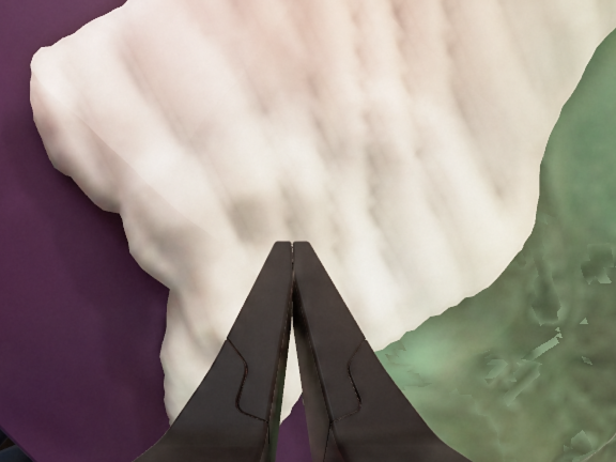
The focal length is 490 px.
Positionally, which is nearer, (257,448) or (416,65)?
(257,448)

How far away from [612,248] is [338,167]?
163mm

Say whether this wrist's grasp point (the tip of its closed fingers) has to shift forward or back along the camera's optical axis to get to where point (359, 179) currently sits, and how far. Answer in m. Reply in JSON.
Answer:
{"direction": "forward", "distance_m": 0.129}

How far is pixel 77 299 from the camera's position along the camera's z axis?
30.1 cm

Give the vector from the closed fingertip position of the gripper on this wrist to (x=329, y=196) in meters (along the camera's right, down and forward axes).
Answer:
(0.016, -0.024, 0.131)

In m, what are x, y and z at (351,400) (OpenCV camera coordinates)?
(0.007, 0.028, 0.083)

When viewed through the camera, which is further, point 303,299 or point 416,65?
point 416,65

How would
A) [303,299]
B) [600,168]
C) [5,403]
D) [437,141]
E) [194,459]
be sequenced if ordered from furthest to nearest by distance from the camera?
[5,403], [600,168], [437,141], [303,299], [194,459]

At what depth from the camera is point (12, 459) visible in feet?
1.492

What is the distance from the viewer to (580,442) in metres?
0.303

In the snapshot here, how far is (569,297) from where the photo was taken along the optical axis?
29.3 centimetres

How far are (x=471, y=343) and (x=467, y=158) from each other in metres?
0.113

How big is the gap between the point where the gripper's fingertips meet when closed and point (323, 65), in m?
0.143

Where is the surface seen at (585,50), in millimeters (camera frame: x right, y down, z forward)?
(137, -89, 254)

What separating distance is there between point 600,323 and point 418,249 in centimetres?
13.1

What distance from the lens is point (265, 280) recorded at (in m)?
0.107

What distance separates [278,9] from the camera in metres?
0.237

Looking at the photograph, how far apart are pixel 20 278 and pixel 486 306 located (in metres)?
0.281

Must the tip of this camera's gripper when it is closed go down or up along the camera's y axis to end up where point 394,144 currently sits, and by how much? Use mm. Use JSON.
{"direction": "up", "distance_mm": 48}

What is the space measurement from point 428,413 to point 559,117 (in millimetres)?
192

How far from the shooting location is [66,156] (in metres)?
0.257

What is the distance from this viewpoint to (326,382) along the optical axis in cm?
8.6

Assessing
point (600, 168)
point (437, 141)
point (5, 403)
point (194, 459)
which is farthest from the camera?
point (5, 403)

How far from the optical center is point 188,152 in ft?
0.842

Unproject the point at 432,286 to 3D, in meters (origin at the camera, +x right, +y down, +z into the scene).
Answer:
(0.062, 0.028, 0.252)

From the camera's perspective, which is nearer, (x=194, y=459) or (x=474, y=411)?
(x=194, y=459)

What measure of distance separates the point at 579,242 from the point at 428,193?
0.104 meters
